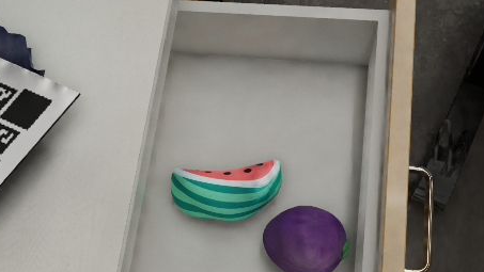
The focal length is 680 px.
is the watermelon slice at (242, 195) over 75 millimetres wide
No.
